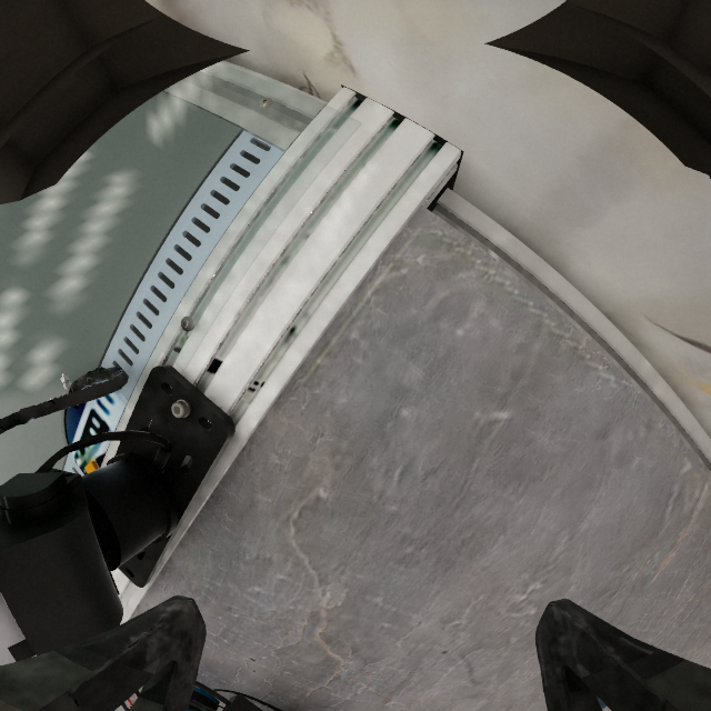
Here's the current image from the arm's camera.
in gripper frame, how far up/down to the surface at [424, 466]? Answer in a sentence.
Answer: You'd move 0.8 inches down.
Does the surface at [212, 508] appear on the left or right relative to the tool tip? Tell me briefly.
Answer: Confirmed: left.
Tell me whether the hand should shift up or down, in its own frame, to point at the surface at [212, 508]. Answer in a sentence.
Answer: Move the gripper down.
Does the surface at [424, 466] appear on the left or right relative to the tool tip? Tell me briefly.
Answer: Confirmed: right.
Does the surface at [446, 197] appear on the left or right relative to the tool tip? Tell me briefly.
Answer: Confirmed: right.
